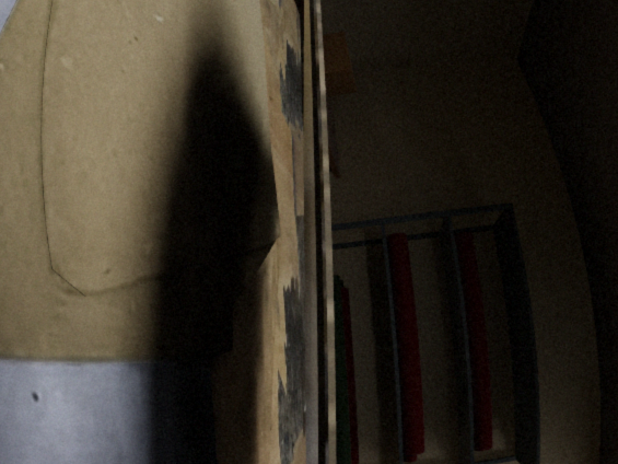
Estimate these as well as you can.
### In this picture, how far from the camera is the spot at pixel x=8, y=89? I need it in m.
0.082 m

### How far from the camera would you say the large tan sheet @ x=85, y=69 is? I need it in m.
0.114 m

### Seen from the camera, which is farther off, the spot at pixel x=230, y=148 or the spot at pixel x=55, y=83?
The spot at pixel x=230, y=148

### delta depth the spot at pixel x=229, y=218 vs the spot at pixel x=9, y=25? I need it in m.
0.156 m

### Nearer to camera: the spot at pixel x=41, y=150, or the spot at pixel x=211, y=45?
The spot at pixel x=41, y=150

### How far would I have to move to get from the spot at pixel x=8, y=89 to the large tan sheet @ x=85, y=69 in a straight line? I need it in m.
0.038 m

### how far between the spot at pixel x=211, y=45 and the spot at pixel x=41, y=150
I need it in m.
0.171 m

